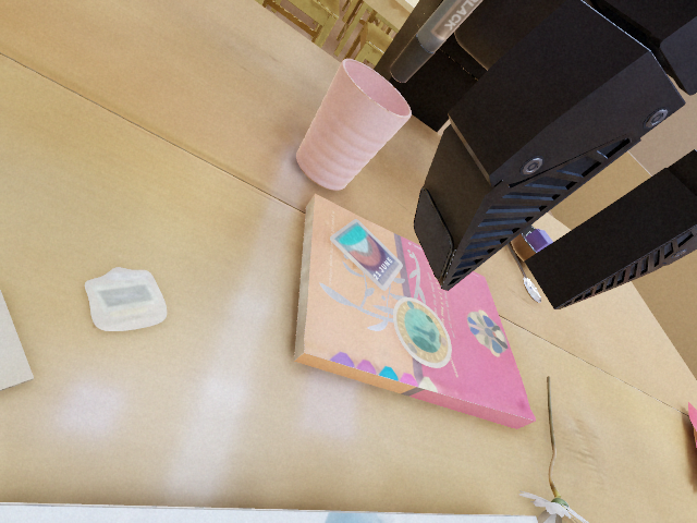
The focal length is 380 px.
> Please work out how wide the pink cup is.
~6.7 cm.
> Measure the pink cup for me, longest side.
~12.2 cm.
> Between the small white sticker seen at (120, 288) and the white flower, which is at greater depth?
The white flower.
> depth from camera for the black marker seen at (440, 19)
~26.8 cm.
